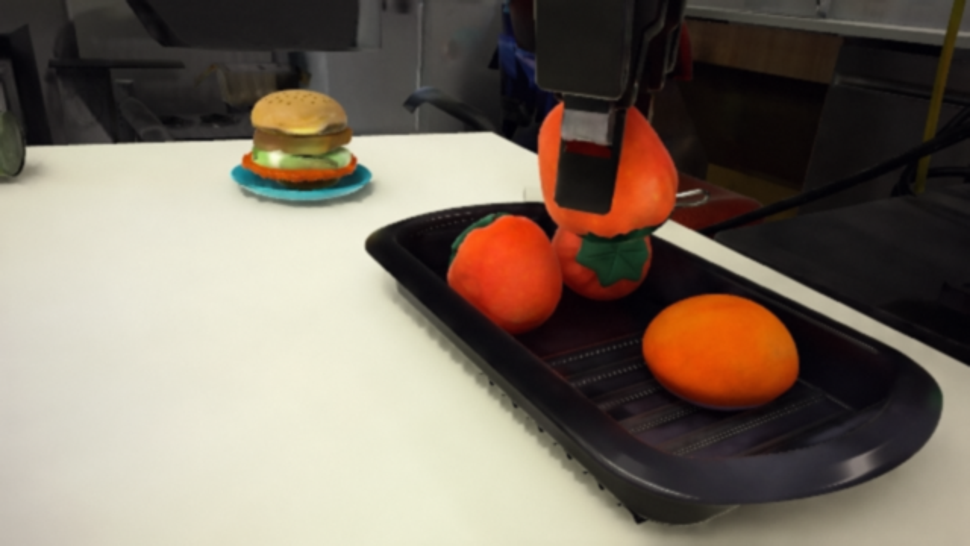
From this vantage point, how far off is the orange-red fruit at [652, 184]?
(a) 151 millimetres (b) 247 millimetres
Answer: b
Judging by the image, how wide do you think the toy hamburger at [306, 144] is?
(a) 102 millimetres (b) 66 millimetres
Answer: b
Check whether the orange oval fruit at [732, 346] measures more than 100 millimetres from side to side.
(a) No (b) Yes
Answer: a
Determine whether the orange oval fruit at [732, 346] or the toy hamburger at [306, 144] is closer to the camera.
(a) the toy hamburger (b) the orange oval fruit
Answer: b
